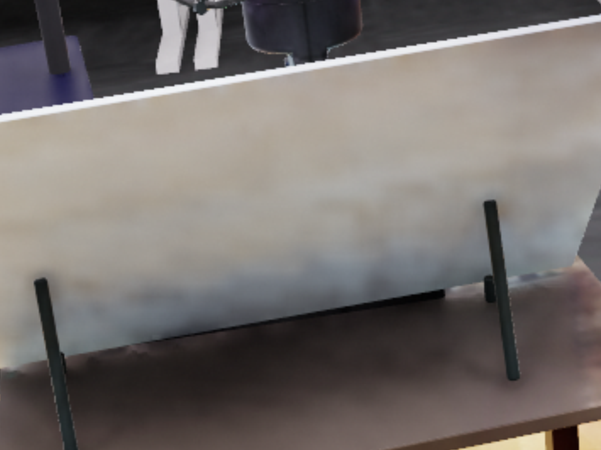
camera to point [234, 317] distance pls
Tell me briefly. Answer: The camera sees point [234, 317] at a depth of 91.6 centimeters.
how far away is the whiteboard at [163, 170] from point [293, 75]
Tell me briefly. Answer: The estimated distance from the whiteboard at [163, 170] to point [293, 75] is 9.9 centimeters.
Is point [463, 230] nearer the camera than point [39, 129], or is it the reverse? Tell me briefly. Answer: Between point [463, 230] and point [39, 129], the lens is nearest to point [39, 129].
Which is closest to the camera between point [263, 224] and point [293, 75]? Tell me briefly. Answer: Of point [263, 224] and point [293, 75], the camera is closer to point [293, 75].
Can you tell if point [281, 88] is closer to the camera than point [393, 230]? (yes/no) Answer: Yes.
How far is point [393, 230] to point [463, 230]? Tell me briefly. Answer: As the crow flies, point [393, 230] to point [463, 230] is 4.7 centimeters.
